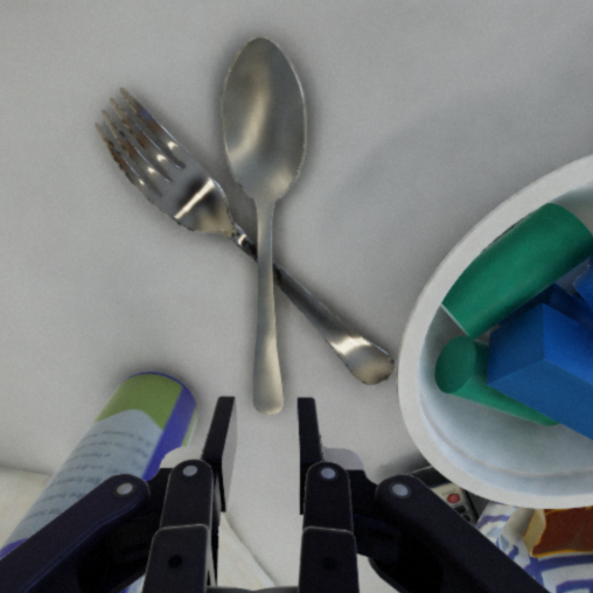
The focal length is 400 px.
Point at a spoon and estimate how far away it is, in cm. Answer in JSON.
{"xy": [267, 155], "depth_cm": 17.6}
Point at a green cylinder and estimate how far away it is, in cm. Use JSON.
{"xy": [538, 251], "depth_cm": 16.2}
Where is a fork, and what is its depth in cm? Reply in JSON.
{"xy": [201, 214], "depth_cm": 17.5}
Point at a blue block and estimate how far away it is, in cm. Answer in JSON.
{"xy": [581, 368], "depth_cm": 15.4}
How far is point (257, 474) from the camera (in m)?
0.260
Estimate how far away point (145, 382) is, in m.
0.213
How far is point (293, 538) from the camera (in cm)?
28.5
